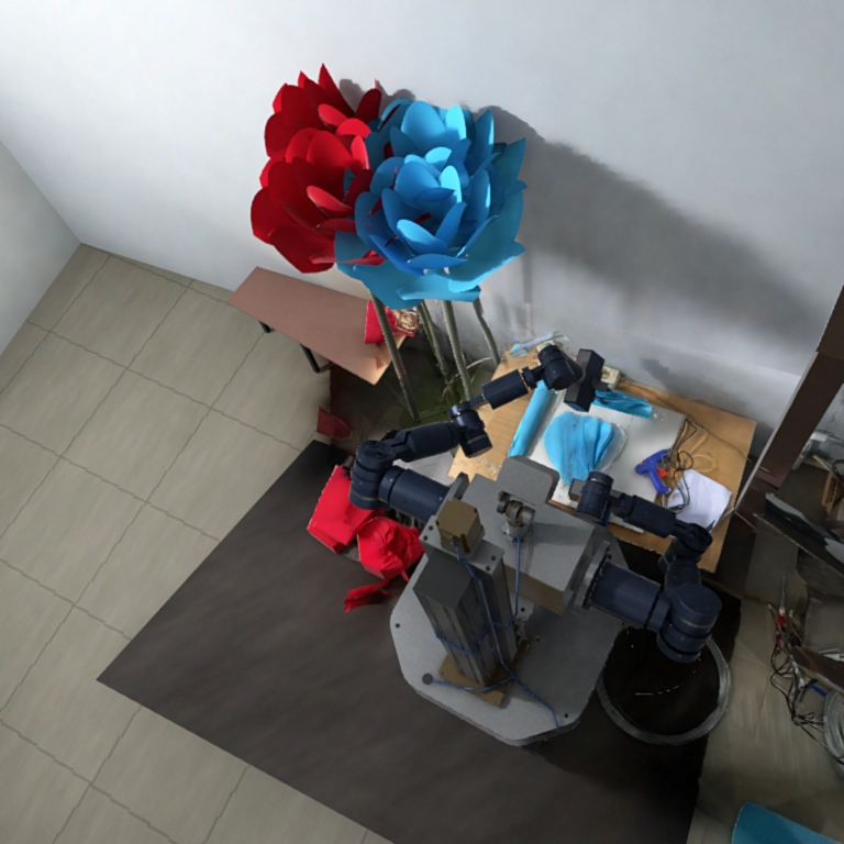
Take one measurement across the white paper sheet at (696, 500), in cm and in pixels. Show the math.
Physical size ≈ 12.3 cm
Edge pixels: (681, 492), (721, 513)
Size in pixels = √((721 − 681)² + (513 − 492)²) = 45 px
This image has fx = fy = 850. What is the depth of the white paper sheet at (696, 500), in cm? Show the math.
Depth = focal length × physical size / size in pixels = 850 × 12.3 / 45 = 232.3 cm
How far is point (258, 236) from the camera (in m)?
1.89
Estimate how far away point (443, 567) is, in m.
1.43
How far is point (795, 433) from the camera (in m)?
1.89
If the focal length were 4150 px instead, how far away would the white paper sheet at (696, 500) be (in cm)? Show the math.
Depth = focal length × physical size / size in pixels = 4150 × 12.3 / 45 = 1134.3 cm
